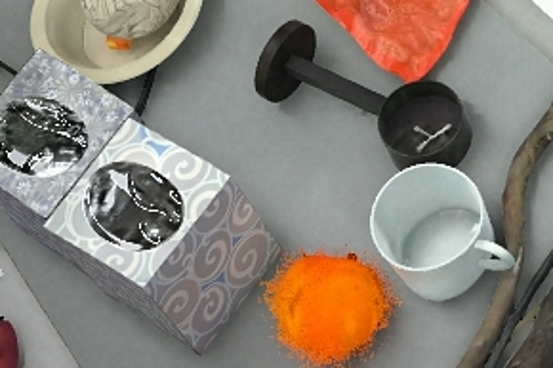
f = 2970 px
Camera-to-orange fluffy ball near (323, 296) range?
Options: 0.5 m | 1.1 m | 2.3 m
2.3 m
Does the swirl patterned tissue box near (134, 224) fit in 0.3 m of space side to side?
Options: No | Yes
Yes
